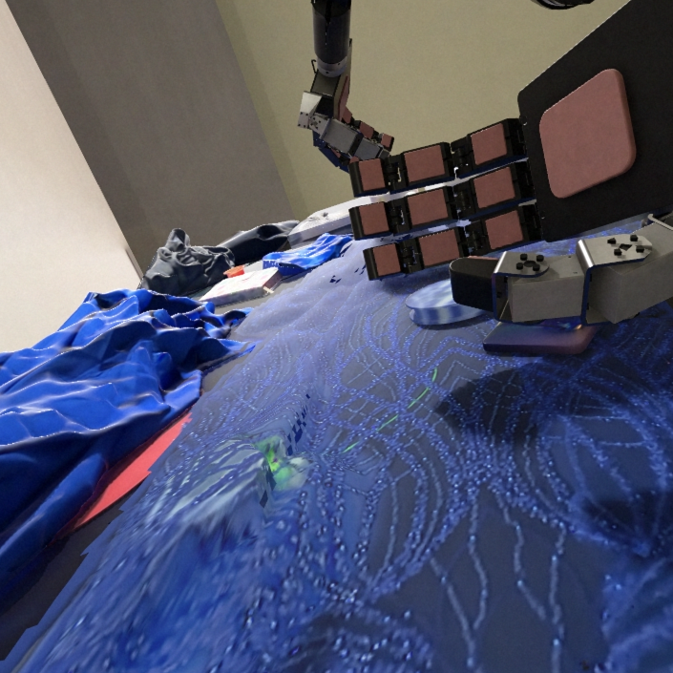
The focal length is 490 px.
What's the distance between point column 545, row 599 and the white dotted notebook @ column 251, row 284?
Around 81.0 cm.

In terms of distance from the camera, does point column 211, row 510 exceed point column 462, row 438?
No

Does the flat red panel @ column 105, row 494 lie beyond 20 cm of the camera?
Yes

